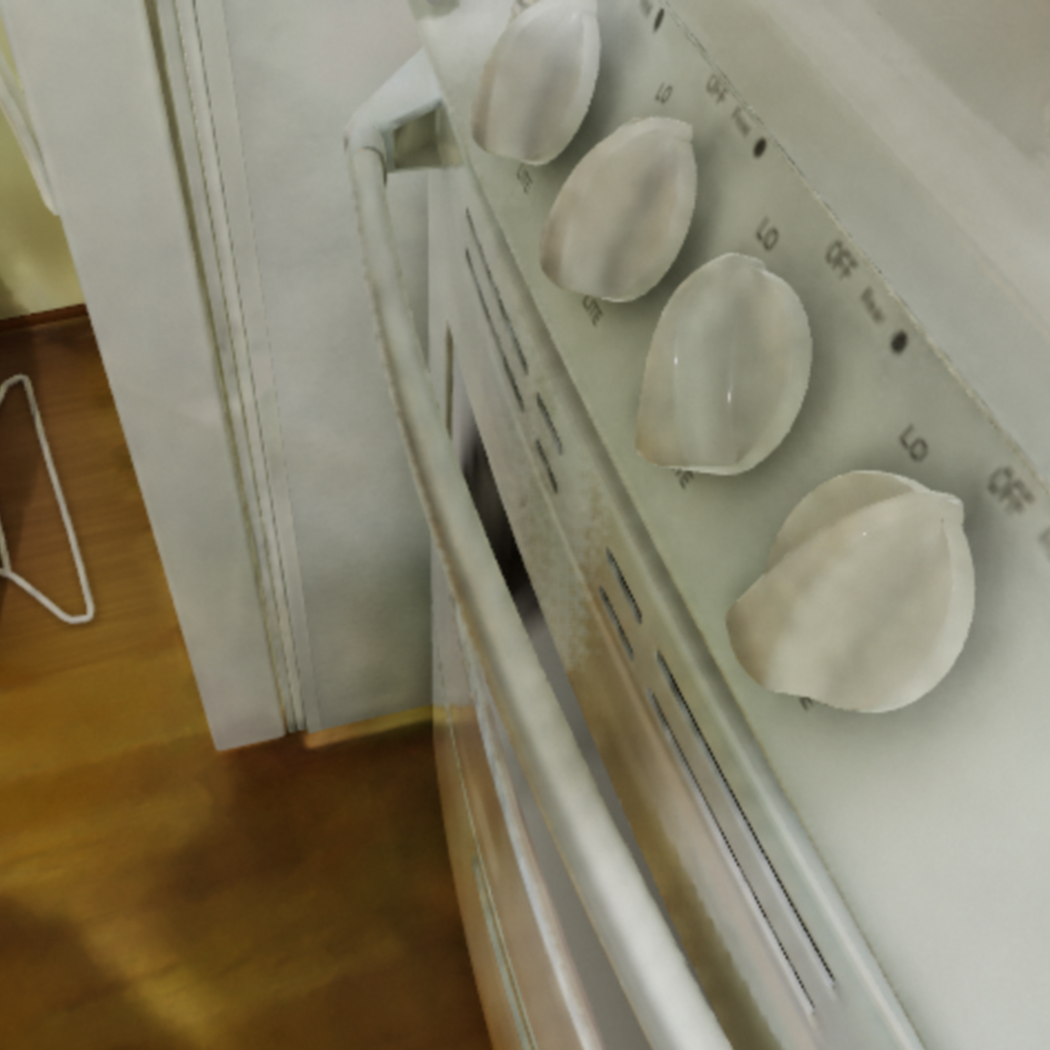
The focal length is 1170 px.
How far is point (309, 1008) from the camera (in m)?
1.036
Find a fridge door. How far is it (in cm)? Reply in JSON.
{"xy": [127, 178], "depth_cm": 65.0}
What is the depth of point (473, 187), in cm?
49.2
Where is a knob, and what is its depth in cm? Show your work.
Location: (635, 236)
Edges: (583, 292), (670, 120)
Size in the image = sqrt((670 - 583)^2 + (292 - 120)^2) = 193 px
Physical size: about 5.2 cm
Distance = focal length * physical size / size in the image = 1170 * 5.2 / 193 = 31.5 cm
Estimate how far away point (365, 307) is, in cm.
77.0
